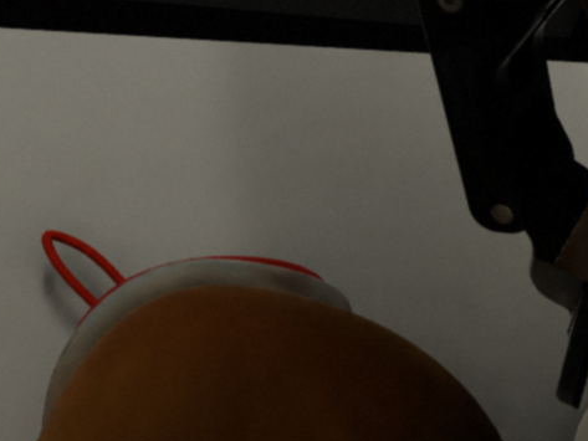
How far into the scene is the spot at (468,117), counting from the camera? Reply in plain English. 18.3 cm or so.
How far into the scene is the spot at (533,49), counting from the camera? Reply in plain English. 19.0 cm or so.
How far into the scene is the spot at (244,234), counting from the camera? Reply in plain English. 31.6 cm or so.
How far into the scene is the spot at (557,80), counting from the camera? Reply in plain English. 41.5 cm or so.
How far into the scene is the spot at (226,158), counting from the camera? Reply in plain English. 34.3 cm or so.
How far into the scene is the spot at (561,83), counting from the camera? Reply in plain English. 41.4 cm or so.
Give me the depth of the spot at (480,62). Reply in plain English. The depth is 17.5 cm.
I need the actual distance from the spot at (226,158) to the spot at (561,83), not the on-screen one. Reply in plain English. Best guess: 16.9 cm.
